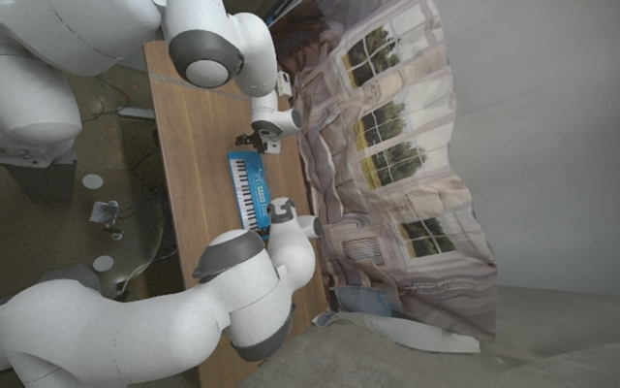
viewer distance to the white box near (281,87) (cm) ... 133.0
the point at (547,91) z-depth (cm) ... 122.4
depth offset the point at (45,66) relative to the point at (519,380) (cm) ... -34.6
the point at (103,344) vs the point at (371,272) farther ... point at (371,272)
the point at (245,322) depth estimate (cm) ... 34.2
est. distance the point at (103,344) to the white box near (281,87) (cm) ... 132.4
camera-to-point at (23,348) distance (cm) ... 32.6
